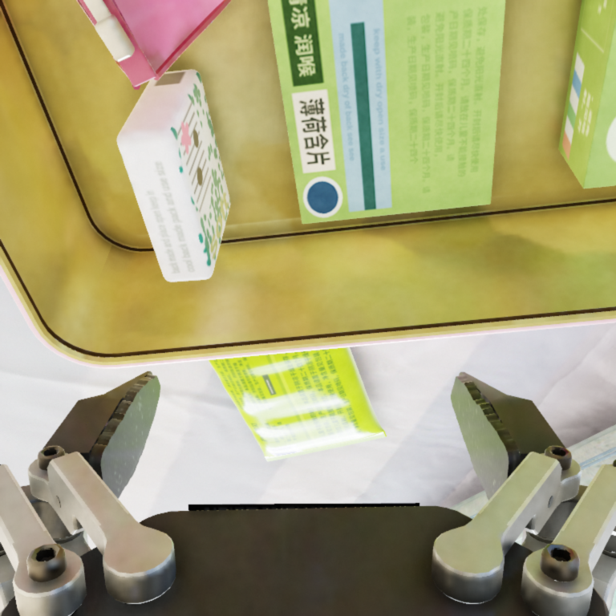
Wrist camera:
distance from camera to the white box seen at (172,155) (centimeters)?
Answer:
about 19.4 cm
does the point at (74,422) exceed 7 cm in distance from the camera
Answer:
yes
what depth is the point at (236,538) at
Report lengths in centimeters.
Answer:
about 11.4 cm
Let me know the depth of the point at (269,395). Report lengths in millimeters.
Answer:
about 310 mm
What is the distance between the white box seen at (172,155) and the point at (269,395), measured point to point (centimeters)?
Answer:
about 14.8 cm
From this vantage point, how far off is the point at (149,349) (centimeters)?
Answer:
about 23.0 cm
